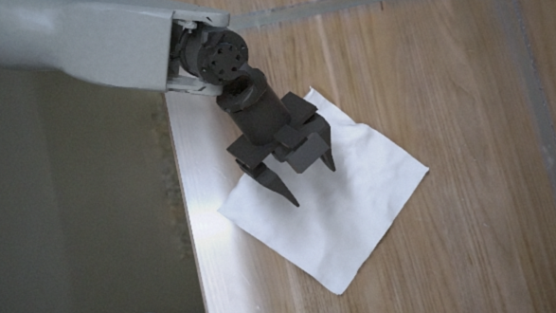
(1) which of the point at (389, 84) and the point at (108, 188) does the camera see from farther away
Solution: the point at (108, 188)
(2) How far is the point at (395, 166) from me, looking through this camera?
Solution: 151 cm
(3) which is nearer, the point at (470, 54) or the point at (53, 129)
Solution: the point at (470, 54)
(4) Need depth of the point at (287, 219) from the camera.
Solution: 150 cm
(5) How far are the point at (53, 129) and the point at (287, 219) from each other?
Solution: 105 cm
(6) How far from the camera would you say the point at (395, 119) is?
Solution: 152 cm
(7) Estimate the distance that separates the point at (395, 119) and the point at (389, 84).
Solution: 5 cm
